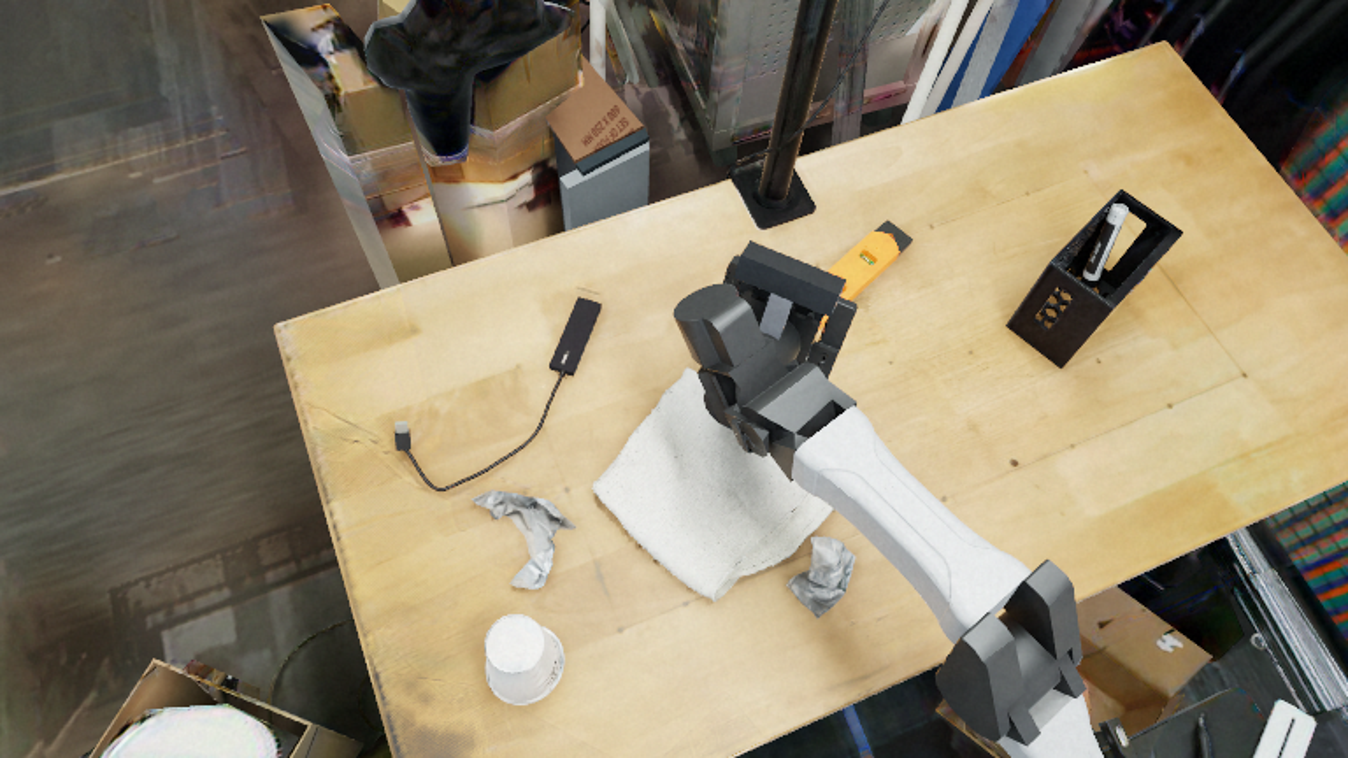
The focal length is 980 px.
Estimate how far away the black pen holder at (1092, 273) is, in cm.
99.6
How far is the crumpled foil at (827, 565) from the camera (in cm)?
96.7
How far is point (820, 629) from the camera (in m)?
0.952
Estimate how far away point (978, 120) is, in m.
1.245
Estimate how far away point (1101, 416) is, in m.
1.065
